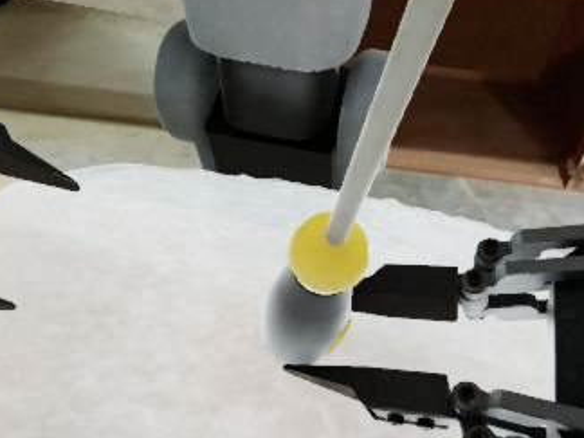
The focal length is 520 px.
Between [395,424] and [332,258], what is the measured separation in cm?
7.3

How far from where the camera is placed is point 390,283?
0.18m

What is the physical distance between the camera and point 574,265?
0.15 m

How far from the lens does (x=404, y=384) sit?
0.16 m

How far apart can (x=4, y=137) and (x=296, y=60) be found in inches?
12.96

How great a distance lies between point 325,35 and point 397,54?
43.4cm

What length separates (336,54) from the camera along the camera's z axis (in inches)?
19.99

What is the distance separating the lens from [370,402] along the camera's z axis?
158mm

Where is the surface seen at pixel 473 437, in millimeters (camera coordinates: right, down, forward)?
(51, 62, 139)

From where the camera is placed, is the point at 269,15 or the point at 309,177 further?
the point at 309,177

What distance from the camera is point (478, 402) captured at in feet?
0.48

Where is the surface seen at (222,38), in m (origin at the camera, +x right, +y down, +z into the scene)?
(-0.064, -0.169, 0.512)

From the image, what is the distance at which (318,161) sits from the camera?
60.6cm

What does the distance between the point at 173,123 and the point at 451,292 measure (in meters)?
0.51

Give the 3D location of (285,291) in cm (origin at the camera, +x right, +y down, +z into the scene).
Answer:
(-0.2, 2.1, 14.8)

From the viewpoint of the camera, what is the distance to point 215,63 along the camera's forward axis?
62.9cm

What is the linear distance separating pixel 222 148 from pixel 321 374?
492mm

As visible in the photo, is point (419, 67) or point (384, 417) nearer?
point (419, 67)

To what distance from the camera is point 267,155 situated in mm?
624

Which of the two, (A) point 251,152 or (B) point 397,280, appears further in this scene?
(A) point 251,152

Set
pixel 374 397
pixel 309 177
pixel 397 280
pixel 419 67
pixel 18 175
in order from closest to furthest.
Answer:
1. pixel 419 67
2. pixel 374 397
3. pixel 397 280
4. pixel 18 175
5. pixel 309 177

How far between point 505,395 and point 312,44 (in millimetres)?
413

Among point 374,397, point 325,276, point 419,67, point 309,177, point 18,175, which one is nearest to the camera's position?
point 419,67
